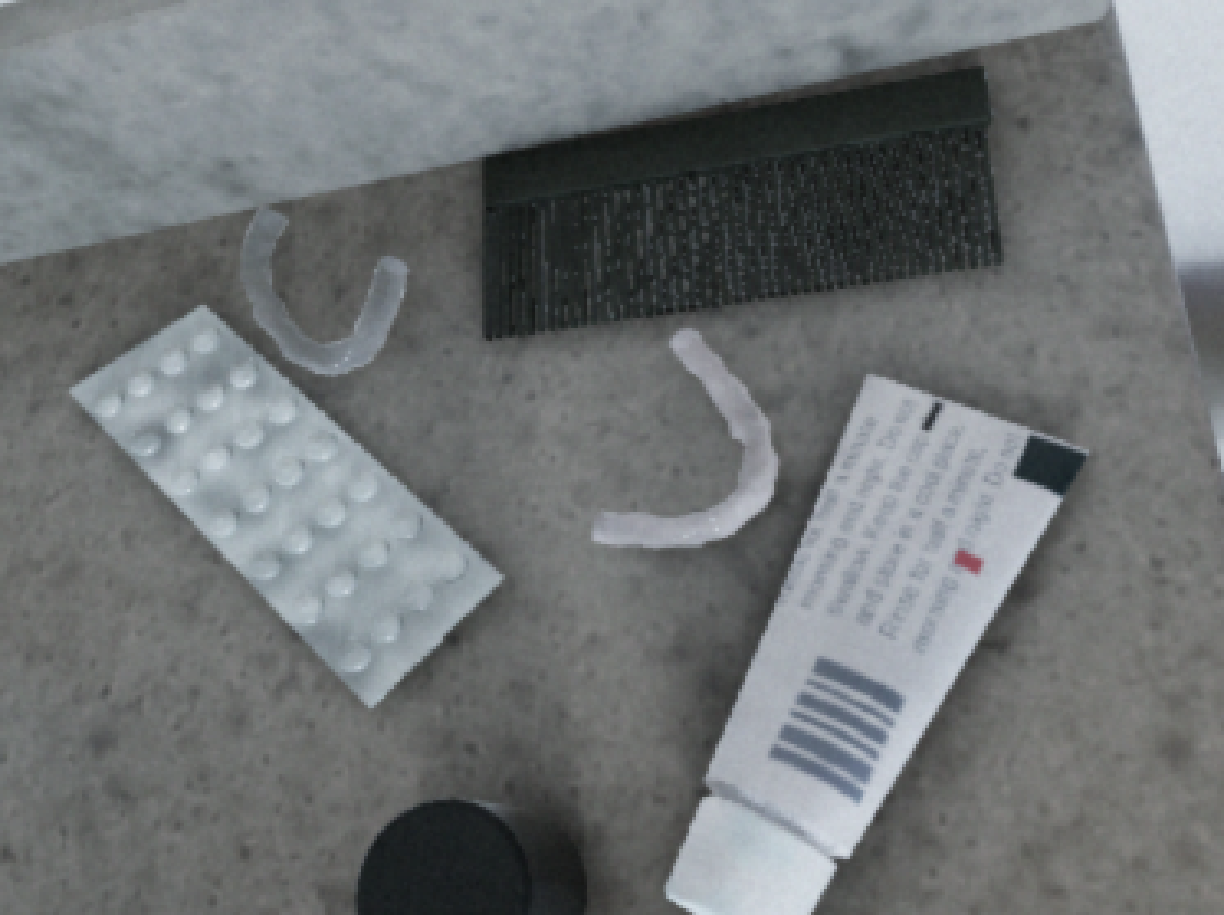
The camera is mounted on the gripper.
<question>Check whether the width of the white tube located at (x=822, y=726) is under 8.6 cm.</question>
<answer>yes</answer>
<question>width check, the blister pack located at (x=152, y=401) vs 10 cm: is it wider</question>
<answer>no</answer>
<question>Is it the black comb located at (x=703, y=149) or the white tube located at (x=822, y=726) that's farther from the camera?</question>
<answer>That's the black comb.</answer>
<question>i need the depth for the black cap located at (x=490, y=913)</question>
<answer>24.5 cm, roughly.</answer>
